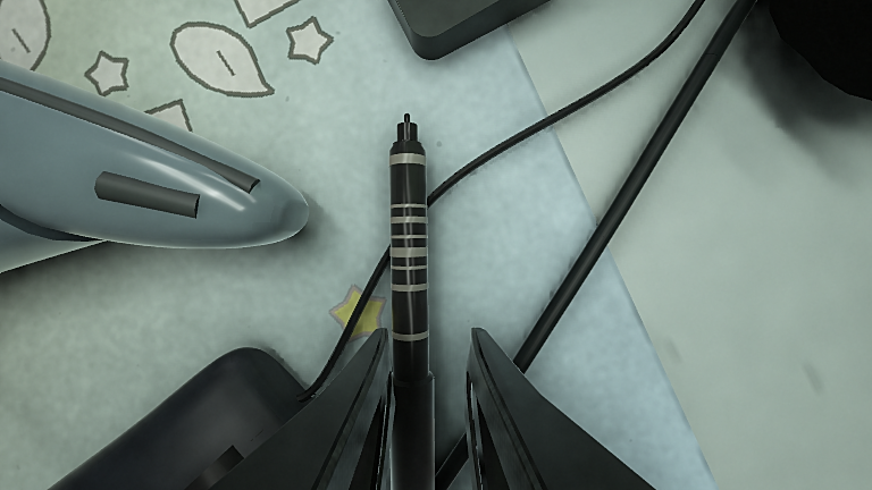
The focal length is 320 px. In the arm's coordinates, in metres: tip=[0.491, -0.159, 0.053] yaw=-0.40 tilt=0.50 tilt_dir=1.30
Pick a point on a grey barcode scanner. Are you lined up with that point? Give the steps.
Grey barcode scanner: at (105, 175)
Spot straight below the gripper: (431, 326)
Error right in the image: about -0.075 m
Error up in the image: about 0.047 m
Image right, in the arm's axes = (cos(yaw), sin(yaw)) = (cos(-0.40), sin(-0.40)) = (0.921, -0.389)
Image up, in the arm's axes = (-sin(yaw), cos(yaw)) = (0.389, 0.921)
Move = error right * image right + error up * image up = -0.075 * (0.921, -0.389) + 0.047 * (0.389, 0.921) = (-0.051, 0.072) m
Target = tip + move = (0.491, -0.159) + (-0.051, 0.072) = (0.440, -0.087) m
Distance to move = sqrt((-0.051)^2 + 0.072^2) = 0.088 m
Lined up (within 0.02 m)? 0.088 >= 0.02, so no
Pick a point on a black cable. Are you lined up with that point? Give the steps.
Black cable: at (592, 247)
Spot straight below the gripper: (431, 326)
Error right in the image: about 0.056 m
Error up in the image: about 0.029 m
Image right, in the arm's axes = (cos(yaw), sin(yaw)) = (cos(-0.40), sin(-0.40)) = (0.921, -0.389)
Image up, in the arm's axes = (-sin(yaw), cos(yaw)) = (0.389, 0.921)
Move = error right * image right + error up * image up = 0.056 * (0.921, -0.389) + 0.029 * (0.389, 0.921) = (0.063, 0.005) m
Target = tip + move = (0.491, -0.159) + (0.063, 0.005) = (0.554, -0.154) m
Distance to move = sqrt(0.063^2 + 0.005^2) = 0.063 m
Lined up (within 0.02 m)? 0.063 >= 0.02, so no
